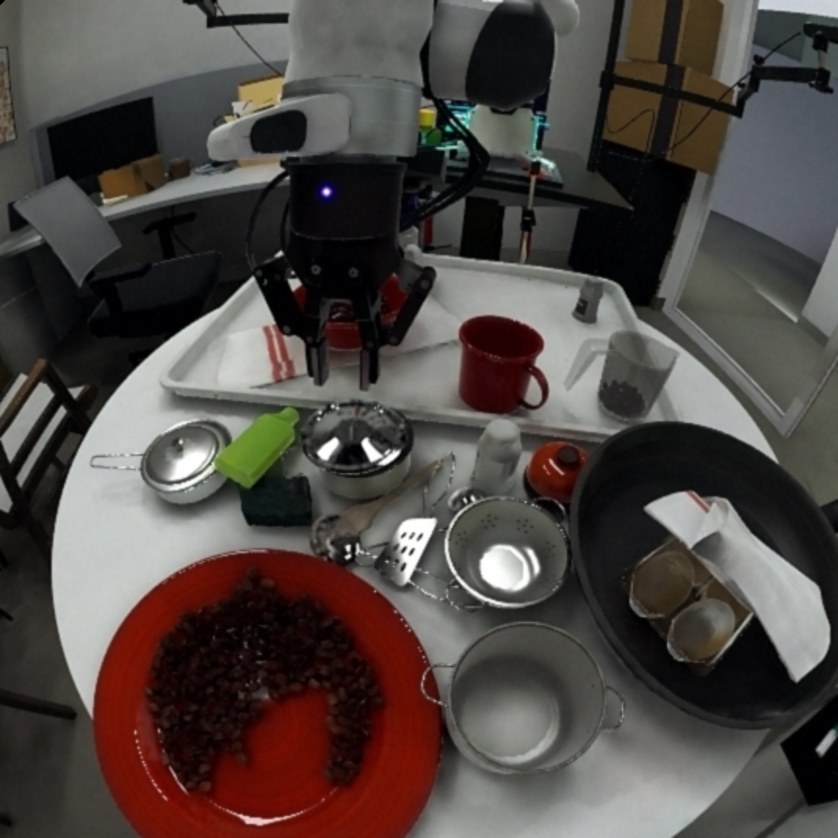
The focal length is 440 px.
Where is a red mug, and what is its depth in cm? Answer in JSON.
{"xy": [498, 368], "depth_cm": 43.0}
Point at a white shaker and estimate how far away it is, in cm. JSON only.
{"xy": [497, 470], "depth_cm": 37.9}
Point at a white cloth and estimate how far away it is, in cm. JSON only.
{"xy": [749, 572], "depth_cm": 22.8}
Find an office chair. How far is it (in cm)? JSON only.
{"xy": [173, 290], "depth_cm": 121.4}
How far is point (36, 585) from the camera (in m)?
0.896
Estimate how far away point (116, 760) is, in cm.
18.3
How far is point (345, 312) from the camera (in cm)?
58.2
